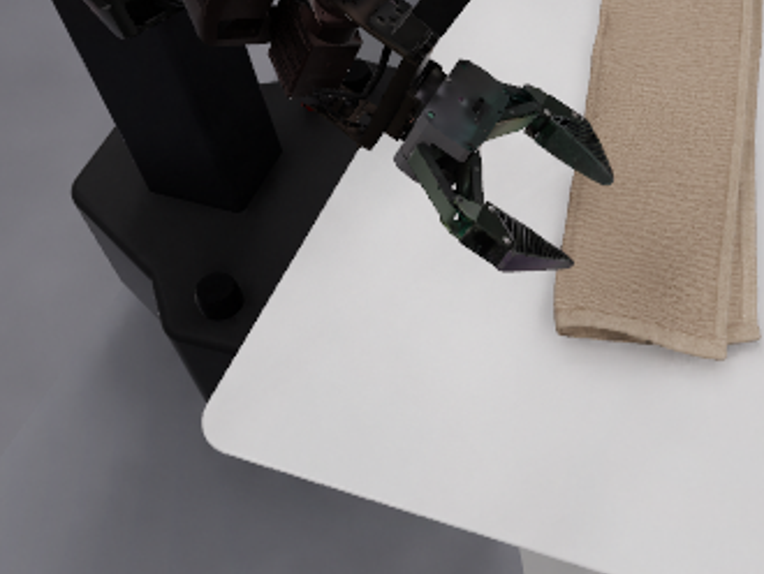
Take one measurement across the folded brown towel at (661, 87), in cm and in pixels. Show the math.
Physical size ≈ 16.7 cm
Edges: (588, 87), (756, 89)
Apparent size = √((756 − 588)² + (89 − 87)²) = 168 px
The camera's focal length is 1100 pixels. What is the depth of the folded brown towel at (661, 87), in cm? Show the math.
Distance from the camera = focal length × physical size ÷ apparent size = 1100 × 16.7 ÷ 168 = 109.3 cm
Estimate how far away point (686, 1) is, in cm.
116.6
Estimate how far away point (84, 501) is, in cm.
181.6
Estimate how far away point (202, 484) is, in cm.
181.3
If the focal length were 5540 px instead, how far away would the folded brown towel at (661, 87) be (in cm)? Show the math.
Distance from the camera = focal length × physical size ÷ apparent size = 5540 × 16.7 ÷ 168 = 550.7 cm
